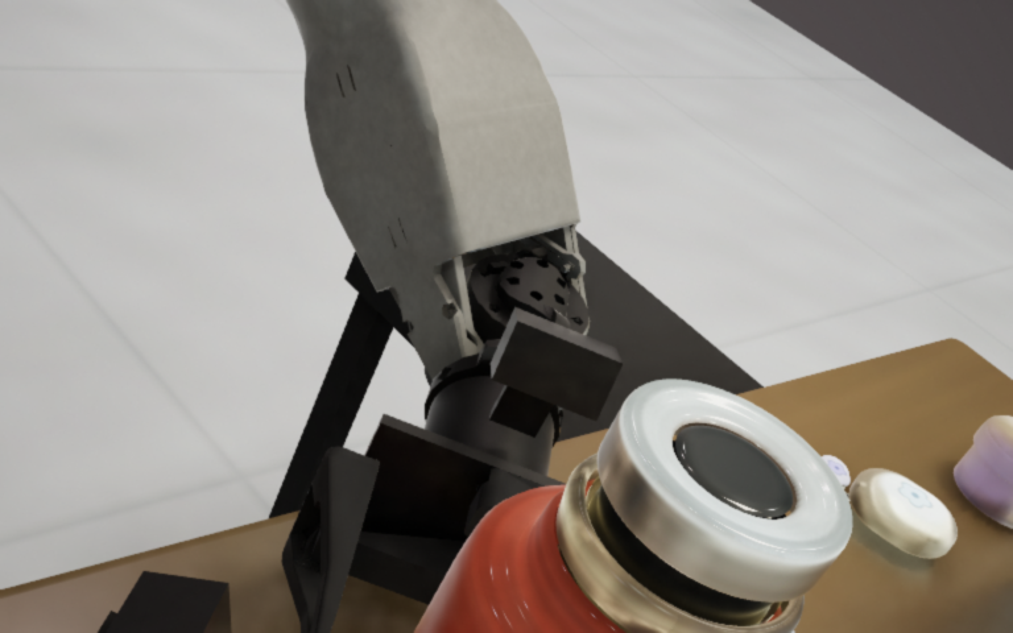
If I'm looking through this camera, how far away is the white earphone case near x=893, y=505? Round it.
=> 0.75 meters.
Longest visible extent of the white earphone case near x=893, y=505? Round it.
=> around 0.06 meters
